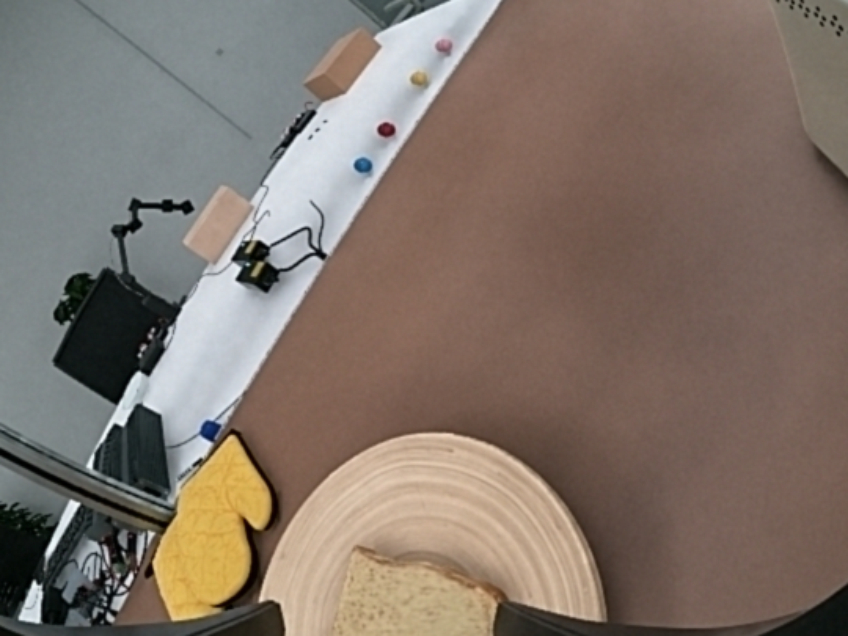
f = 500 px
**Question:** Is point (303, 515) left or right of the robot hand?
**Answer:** I'm going with left.

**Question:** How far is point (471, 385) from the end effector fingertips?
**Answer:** 12.4 in, roughly.

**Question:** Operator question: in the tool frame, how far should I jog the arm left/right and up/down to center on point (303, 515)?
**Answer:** To center point (303, 515) on the tool axis, the gripper moves 2.9 in to the left and 7.4 in down.

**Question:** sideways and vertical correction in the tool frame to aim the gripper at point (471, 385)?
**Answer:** Go 2.7 in to the right and 3.1 in down.

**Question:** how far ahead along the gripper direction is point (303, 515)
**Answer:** 10.2 in or so.

